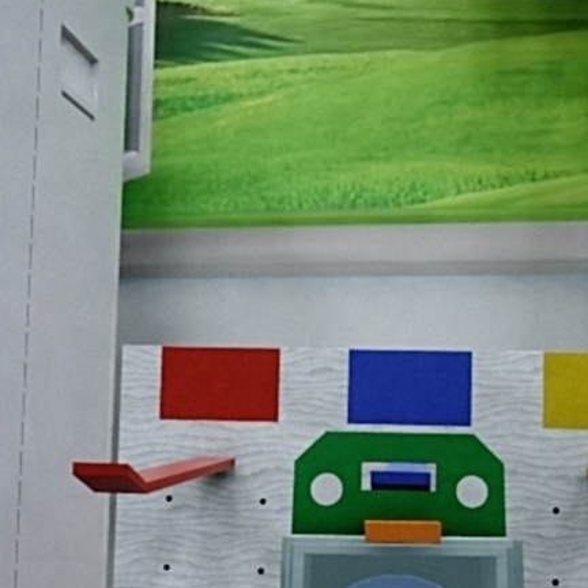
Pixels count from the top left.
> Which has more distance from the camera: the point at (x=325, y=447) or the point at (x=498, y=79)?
The point at (x=498, y=79)
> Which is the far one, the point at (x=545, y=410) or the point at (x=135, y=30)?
The point at (x=135, y=30)
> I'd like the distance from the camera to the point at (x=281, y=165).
~43 in
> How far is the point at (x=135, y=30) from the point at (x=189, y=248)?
~16 in
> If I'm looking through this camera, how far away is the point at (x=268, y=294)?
~41 in
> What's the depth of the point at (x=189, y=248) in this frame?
~43 in
